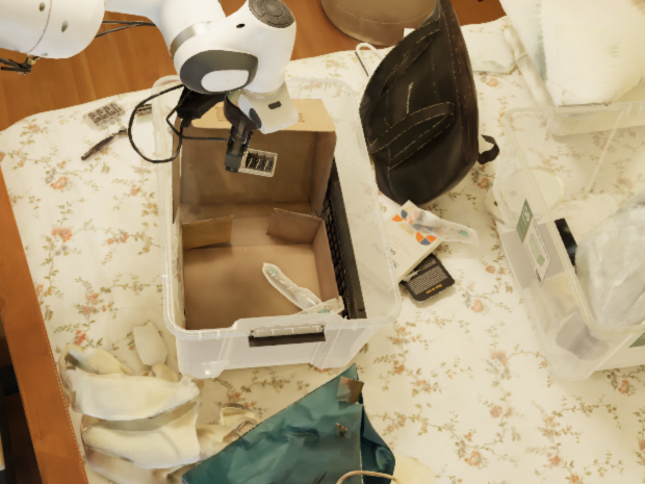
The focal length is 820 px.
Input: Check whether the distance from the camera to the clear plastic basket seen at 323,344 is below 2 m.
Output: Yes
Input: Report the point-to-point distance between the clear plastic basket seen at 323,344 and the teal bag seen at 333,438. Reply in plain English.
Output: roughly 0.24 m
Input: The teal bag seen at 333,438 nearer to the lens than the black tote bag seen at 435,70?
Output: Yes
Input: Please compare pixel 294,192 and pixel 416,443 and say which is nearer to the camera. Reply in plain English.
Output: Going with pixel 416,443.
Input: How far is pixel 220,156 from where the picture was taken? Reply in plain English.
Output: 1.65 m.
Input: I want to know how far pixel 484,251 is from the camera. Reply in plain English.
Output: That's 1.78 m.
Input: Pixel 378,16 is how far from the camera? Reply in plain English.
Output: About 2.97 m.
Input: How far from the camera would you say pixel 463,470 is? Reply in plain English.
Output: I'd say 1.48 m.
